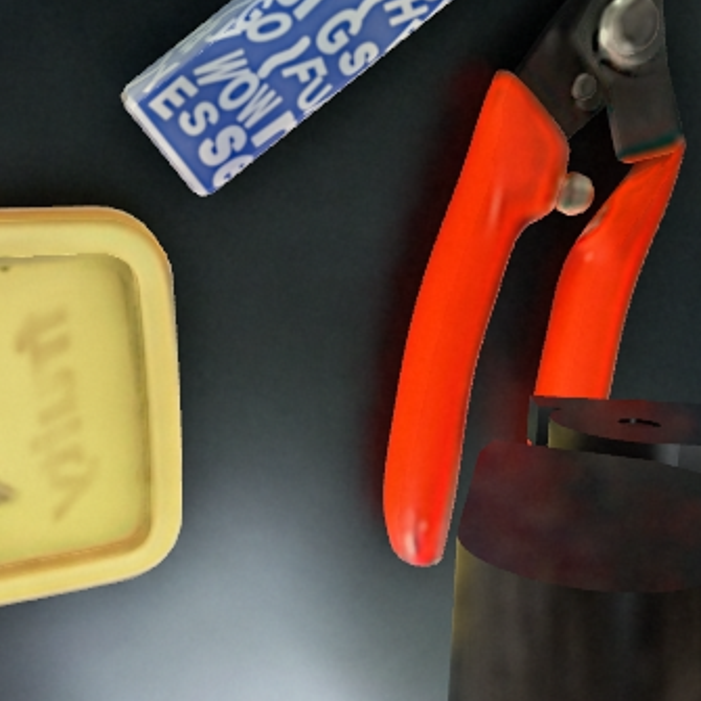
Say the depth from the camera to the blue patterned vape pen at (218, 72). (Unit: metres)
Approx. 0.176m.
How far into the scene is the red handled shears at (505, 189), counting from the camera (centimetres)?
Approx. 20.3cm.
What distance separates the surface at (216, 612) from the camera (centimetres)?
Approx. 23.8cm.
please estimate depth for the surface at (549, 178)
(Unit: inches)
Approx. 8.1in.
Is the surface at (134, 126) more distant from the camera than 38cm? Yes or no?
No.
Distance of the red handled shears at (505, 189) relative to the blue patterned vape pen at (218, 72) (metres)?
Approx. 0.059m.
